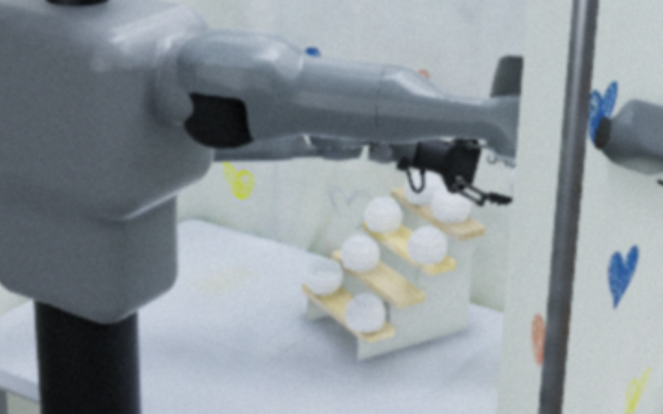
(1) Which of the point at (x=32, y=17) and the point at (x=255, y=153) is at the front, depth-wise?
Solution: The point at (x=32, y=17)
(2) Please tell me whether the point at (x=205, y=223) or the point at (x=56, y=195) is farther from the camera.
Solution: The point at (x=205, y=223)
(3) Depth to the point at (x=273, y=74), please. Roughly is fine.
Solution: 1.6 metres
(4) Is the point at (x=153, y=287) more distant from the camera than 4 metres?
Solution: No
(5) Could you estimate how far the point at (x=15, y=289) is from the camera? Roughly is fine.
Solution: 1.9 metres
(6) Could you work out the distance between the point at (x=255, y=153) and the point at (x=15, y=289)? Roughly is fine.
Solution: 0.4 metres
(7) distance the point at (x=153, y=287) and the point at (x=56, y=195)
Roughly is fine.
Solution: 0.2 metres
(8) What's the 3D distance the point at (x=205, y=223) to the point at (x=273, y=74)? Roughly is fine.
Solution: 1.1 metres
